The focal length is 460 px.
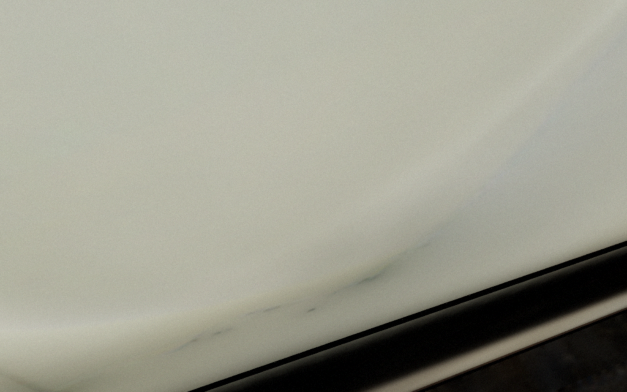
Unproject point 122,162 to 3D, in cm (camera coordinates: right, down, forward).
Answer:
(-4.1, -0.7, 9.7)

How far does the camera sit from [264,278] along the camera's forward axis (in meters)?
0.177

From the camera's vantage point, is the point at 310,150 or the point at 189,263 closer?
the point at 310,150

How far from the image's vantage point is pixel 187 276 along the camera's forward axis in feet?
0.499

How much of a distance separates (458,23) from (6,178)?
0.097 metres

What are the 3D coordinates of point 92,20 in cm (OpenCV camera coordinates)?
(-3.4, -2.7, 7.0)

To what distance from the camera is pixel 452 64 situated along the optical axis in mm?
108

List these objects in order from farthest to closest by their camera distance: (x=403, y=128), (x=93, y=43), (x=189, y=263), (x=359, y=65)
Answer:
(x=189, y=263) → (x=403, y=128) → (x=359, y=65) → (x=93, y=43)

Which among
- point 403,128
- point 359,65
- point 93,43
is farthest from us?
point 403,128

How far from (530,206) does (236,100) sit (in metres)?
0.170

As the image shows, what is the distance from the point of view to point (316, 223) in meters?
0.153

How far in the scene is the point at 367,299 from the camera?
25.0 centimetres

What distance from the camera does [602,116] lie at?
0.528 ft

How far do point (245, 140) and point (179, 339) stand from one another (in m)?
0.129

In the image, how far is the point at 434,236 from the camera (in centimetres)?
20.3

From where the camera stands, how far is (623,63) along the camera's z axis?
13.5cm

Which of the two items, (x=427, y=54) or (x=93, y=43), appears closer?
(x=93, y=43)

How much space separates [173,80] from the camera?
0.276 ft

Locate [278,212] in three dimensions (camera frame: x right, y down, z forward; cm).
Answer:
(-1.1, 0.5, 13.8)

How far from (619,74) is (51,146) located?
15.5cm

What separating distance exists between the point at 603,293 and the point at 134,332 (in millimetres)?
666

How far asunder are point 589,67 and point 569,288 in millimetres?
424
